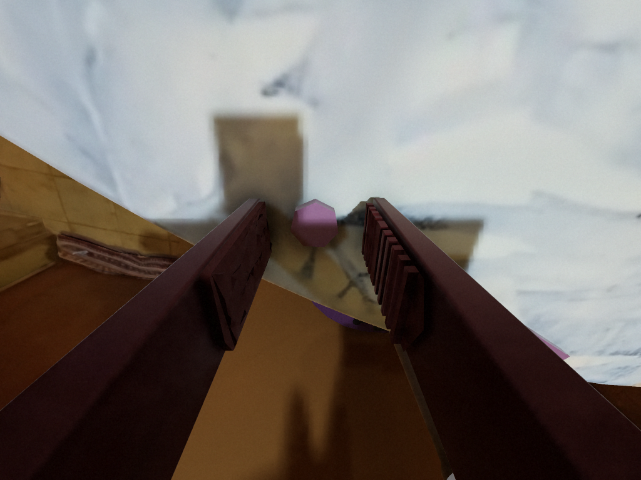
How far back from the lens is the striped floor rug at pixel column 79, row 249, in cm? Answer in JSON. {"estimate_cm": 88.9}
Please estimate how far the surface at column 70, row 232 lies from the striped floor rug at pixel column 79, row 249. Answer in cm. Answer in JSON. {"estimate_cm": 7.5}
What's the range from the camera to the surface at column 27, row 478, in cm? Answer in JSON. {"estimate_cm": 1.6}
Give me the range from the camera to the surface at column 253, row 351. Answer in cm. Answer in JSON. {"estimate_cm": 59.3}
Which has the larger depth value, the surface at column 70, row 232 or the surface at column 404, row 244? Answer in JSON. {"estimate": "surface at column 70, row 232"}
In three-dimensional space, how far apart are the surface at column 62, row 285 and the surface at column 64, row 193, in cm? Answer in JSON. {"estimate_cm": 36.6}
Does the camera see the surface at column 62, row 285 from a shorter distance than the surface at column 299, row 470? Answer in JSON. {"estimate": false}
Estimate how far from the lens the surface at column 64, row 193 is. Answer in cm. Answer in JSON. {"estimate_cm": 80.4}
